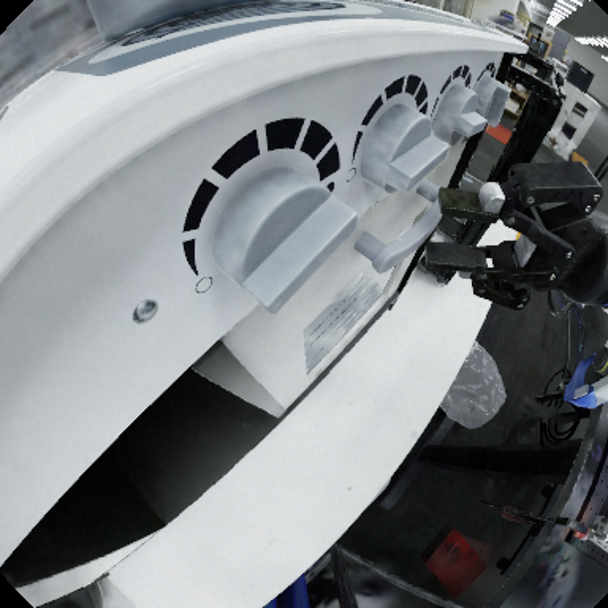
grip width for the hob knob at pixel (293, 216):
4 cm
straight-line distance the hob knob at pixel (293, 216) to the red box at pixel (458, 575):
167 cm
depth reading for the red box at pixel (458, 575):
79 cm
